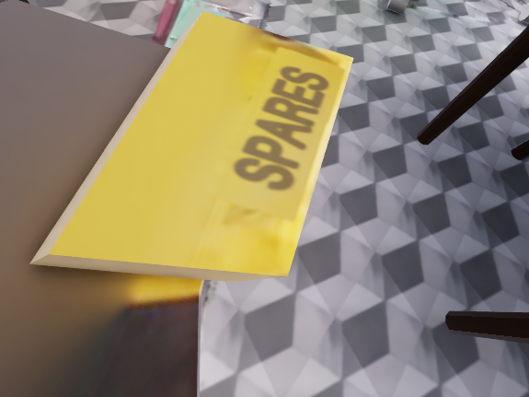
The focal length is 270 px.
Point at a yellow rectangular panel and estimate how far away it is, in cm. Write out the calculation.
Pixel: (220, 170)
Opposite edges: (113, 136), (311, 196)
Span in pixels = √((311 - 113)² + (196 - 136)²) = 207 px
True span ≈ 8.3 cm
Distance = focal length × true span / span in pixels = 270 × 8.3 / 207 = 10.8 cm
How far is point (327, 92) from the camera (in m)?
0.13
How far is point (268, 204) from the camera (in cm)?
10.2
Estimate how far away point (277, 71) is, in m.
0.13
